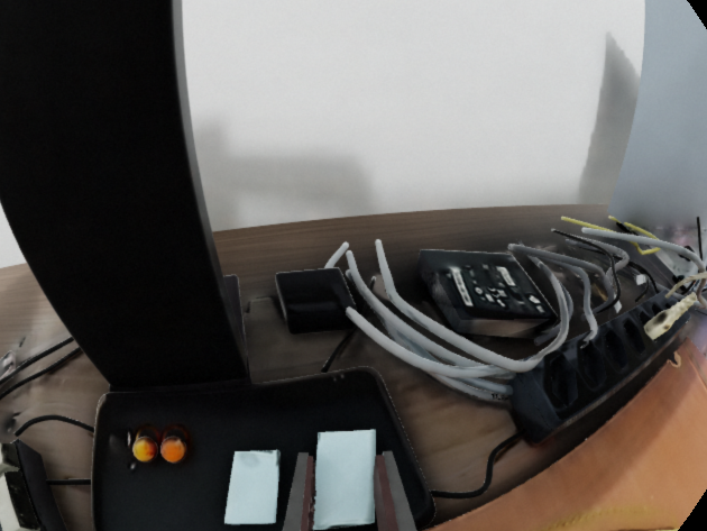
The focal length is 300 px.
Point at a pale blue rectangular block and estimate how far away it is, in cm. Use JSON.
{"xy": [257, 504], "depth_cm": 9.5}
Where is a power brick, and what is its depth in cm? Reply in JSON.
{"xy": [465, 300], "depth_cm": 19.9}
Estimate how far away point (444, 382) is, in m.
0.166
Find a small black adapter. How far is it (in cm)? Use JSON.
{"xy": [301, 303], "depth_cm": 19.3}
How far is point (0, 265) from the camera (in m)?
0.285
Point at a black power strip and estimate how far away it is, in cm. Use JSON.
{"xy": [571, 395], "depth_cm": 12.2}
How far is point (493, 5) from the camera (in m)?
0.246
